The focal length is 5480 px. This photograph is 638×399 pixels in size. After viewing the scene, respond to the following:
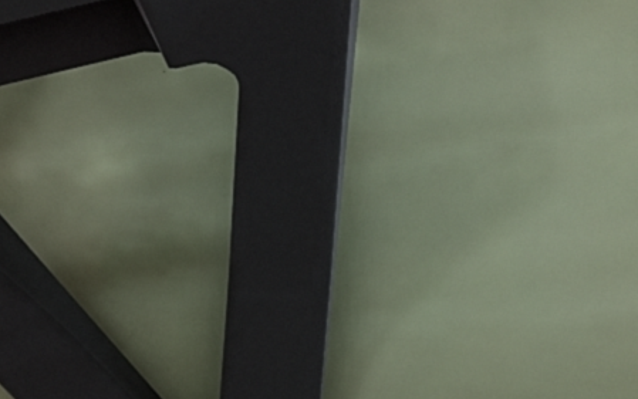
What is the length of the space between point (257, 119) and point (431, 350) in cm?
3.9

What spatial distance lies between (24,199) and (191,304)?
23 millimetres

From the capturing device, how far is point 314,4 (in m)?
0.51

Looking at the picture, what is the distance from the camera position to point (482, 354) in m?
0.55

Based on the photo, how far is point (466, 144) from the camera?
0.55 m

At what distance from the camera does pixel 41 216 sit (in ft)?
1.85

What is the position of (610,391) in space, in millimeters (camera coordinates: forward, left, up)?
(546, -29, -19)

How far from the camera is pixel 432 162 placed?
552mm

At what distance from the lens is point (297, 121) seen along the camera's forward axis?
523 millimetres

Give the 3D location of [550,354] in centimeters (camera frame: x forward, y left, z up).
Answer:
(54.6, -2.3, -1.5)

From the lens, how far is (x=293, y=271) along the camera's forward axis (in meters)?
0.54

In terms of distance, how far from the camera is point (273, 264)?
536 millimetres

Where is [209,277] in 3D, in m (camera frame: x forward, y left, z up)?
(0.555, 0.011, -0.008)

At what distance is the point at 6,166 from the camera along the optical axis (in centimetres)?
56.9
